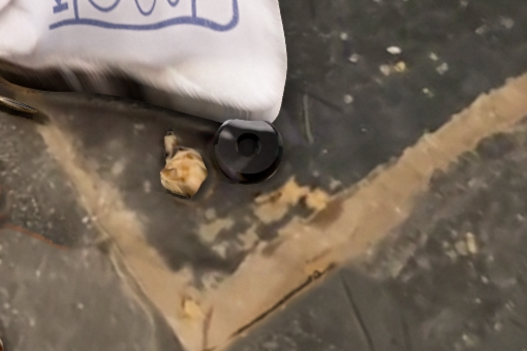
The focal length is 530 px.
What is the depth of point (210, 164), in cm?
50.3
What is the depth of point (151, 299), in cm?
46.9
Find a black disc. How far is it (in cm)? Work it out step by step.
Position in the image: (236, 161)
Endpoints: (213, 151), (283, 151)
Size in the image = 283 − 213 = 70 px
Physical size ≈ 6.5 cm
Depth = focal length × physical size ÷ size in the image = 530 × 6.5 ÷ 70 = 49.2 cm
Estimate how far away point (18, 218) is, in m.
0.475
